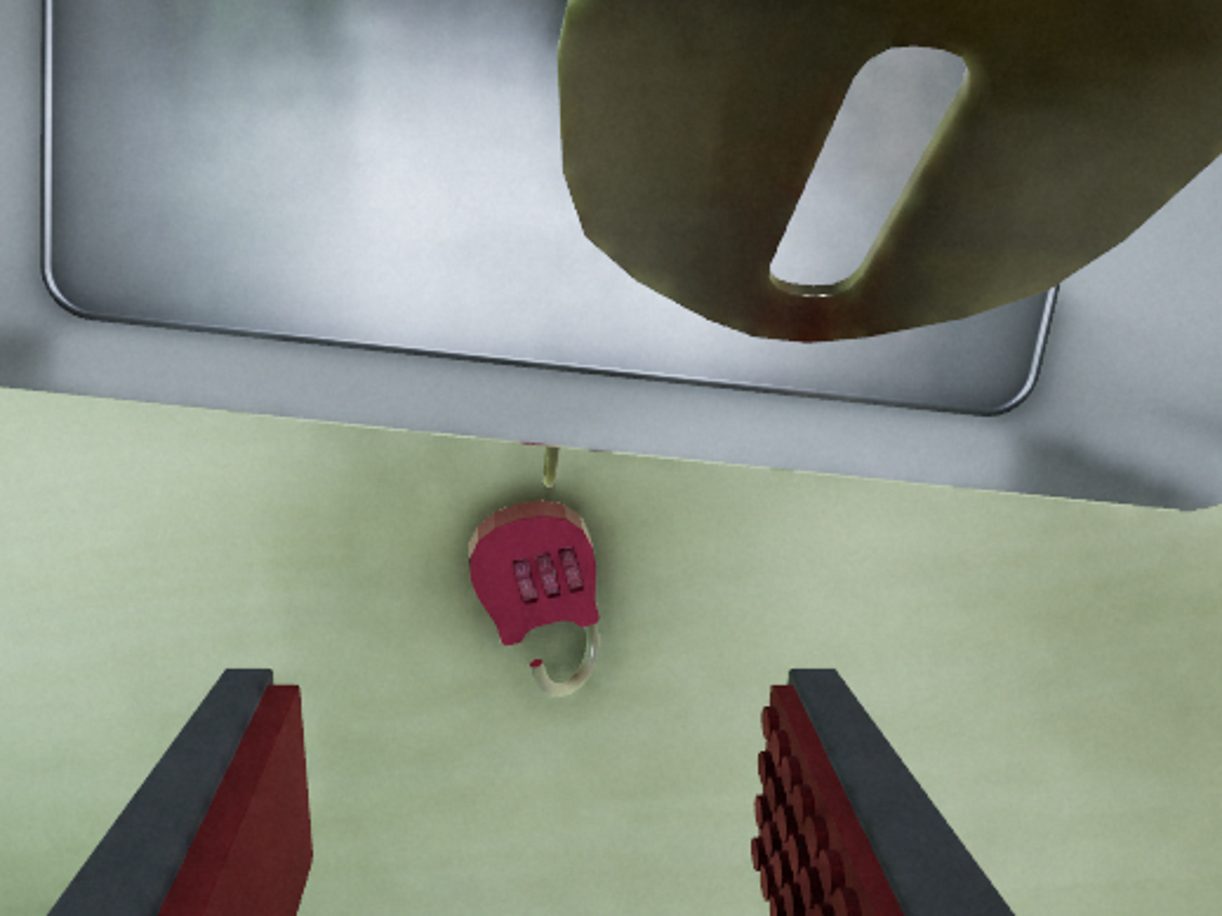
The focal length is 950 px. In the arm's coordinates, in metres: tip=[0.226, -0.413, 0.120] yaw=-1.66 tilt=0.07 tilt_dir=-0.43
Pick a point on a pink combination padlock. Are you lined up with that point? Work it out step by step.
Pink combination padlock: pixel (516, 549)
Where the gripper would land: (516, 439)
Gap right in the picture ≈ 0.000 m
Gap up in the picture ≈ -0.024 m
Picture right, in the arm's axes = (cos(yaw), sin(yaw)) = (cos(-1.66), sin(-1.66)) = (-0.089, -0.996)
Picture up, in the arm's axes = (-sin(yaw), cos(yaw)) = (0.996, -0.089)
Move = gap right × picture right + gap up × picture up = 0.000 × (-0.089, -0.996) + (-0.024) × (0.996, -0.089) = (-0.024, 0.002) m
New position = tip + move = (0.226, -0.413) + (-0.024, 0.002) = (0.202, -0.411) m
Length of the move = √((-0.024)² + 0.002²) = 0.024 m
Lined up (within 0.02 m)? 0.024 ≥ 0.02, so no
